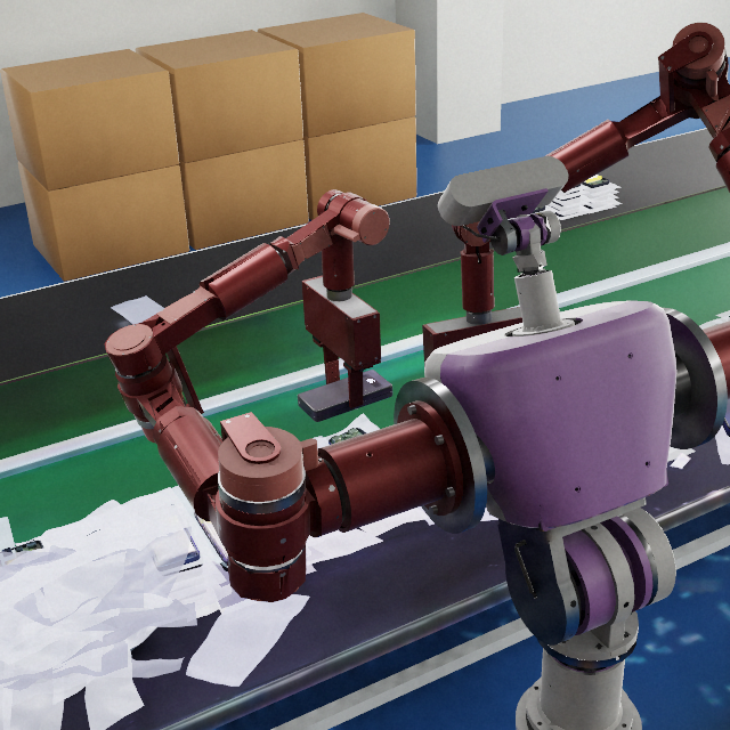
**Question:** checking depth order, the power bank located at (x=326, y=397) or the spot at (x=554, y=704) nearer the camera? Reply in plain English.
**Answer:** Should be the spot at (x=554, y=704).

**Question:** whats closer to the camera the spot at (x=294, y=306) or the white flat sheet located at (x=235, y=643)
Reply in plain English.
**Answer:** The white flat sheet located at (x=235, y=643) is the nearer one.

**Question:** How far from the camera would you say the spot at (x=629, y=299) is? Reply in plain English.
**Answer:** I'd say 2.54 meters.

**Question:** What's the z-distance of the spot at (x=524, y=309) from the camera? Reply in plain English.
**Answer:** The camera is 1.28 meters from the spot at (x=524, y=309).

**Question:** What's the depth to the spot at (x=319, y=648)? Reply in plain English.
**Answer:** That's 1.58 meters.

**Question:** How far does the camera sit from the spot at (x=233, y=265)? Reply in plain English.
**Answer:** 1.48 meters from the camera.

